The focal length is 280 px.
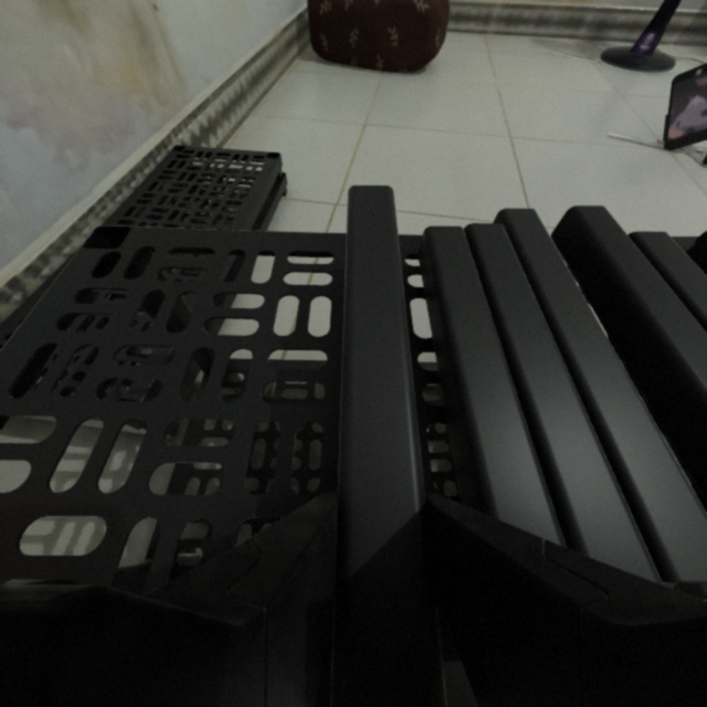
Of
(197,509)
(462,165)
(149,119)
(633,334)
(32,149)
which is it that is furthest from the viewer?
(462,165)

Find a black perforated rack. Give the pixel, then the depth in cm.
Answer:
(251, 211), 46.8 cm

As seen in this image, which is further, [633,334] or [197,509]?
[633,334]

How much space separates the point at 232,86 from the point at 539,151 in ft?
2.674

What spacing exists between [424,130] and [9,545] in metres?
1.028

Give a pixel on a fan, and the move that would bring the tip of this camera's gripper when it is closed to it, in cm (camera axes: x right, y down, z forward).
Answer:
(645, 59), offset (108.8, -114.6, 98.3)

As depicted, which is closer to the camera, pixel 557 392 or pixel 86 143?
pixel 557 392

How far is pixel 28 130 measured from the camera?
36.0cm

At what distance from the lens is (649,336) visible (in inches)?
4.83

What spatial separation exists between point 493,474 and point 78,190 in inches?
24.95

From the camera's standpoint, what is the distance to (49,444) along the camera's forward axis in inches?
4.57

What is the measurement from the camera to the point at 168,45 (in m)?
0.546

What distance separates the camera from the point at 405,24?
932 millimetres

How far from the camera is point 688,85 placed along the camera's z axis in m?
0.671

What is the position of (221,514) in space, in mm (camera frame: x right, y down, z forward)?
(-49, 60, 105)

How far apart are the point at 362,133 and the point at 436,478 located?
35.06 inches

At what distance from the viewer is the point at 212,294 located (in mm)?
162

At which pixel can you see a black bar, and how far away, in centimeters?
[379, 626], 5.7 centimeters

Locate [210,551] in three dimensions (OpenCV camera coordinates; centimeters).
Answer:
(-5.0, 6.9, 9.9)

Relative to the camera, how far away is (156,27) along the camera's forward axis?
516mm
